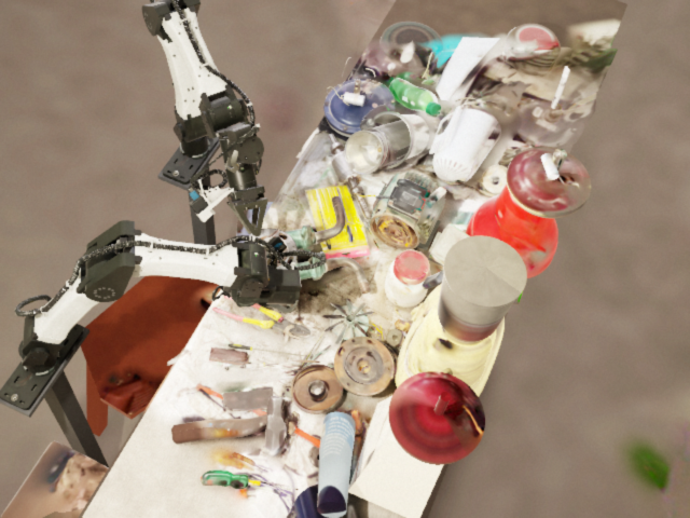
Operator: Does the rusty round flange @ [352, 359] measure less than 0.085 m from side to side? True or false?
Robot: false
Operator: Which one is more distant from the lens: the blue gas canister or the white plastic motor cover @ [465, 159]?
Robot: The white plastic motor cover is farther.
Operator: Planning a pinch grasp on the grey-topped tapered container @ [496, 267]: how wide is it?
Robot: 0.13 m wide.
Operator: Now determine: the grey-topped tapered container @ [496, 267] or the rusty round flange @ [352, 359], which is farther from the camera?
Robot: Farther: the rusty round flange
